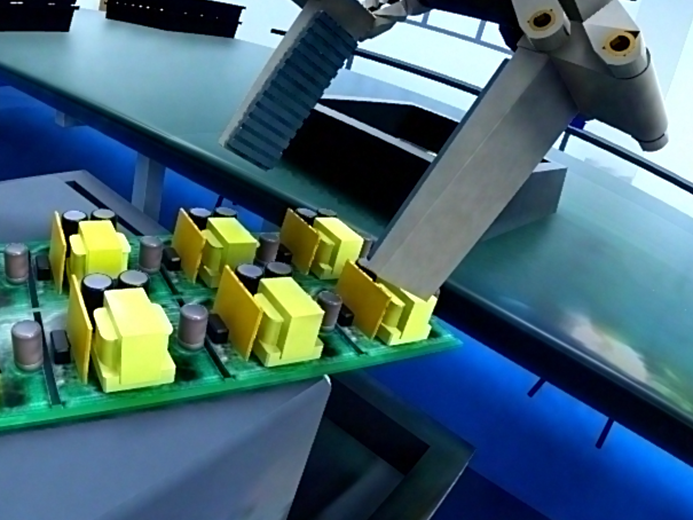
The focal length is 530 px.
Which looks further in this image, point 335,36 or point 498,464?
point 498,464

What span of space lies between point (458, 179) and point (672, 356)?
23.7 cm

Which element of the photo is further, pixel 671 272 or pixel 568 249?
pixel 671 272

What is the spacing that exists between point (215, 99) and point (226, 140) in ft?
1.32

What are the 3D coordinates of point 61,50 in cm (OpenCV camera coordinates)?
(-42.0, -32.2, 67.1)

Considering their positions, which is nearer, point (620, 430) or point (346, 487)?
point (346, 487)

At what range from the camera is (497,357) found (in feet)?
5.48

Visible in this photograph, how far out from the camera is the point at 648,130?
96 mm

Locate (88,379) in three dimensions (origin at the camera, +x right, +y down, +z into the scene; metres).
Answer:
(-0.055, 0.024, 0.100)

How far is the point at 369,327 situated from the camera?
146 mm

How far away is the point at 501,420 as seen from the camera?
4.470ft

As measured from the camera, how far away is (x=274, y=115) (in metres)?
0.17

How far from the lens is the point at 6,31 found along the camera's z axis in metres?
0.83

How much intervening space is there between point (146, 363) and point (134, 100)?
0.41 metres

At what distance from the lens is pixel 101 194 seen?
0.40 meters

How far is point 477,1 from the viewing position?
0.13 m

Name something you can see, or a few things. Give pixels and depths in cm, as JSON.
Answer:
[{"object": "circuit board", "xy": [324, 276], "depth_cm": 17.1}]
